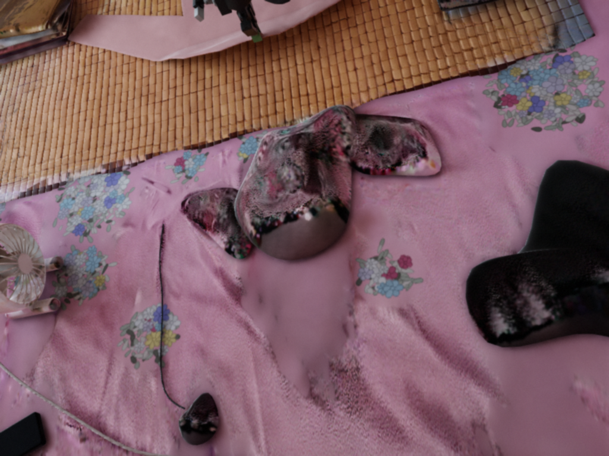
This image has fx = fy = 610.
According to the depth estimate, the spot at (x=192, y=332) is 1.34 m from the camera.
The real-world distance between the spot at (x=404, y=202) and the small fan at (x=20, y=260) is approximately 0.87 m.
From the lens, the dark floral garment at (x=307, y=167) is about 1.36 m away.
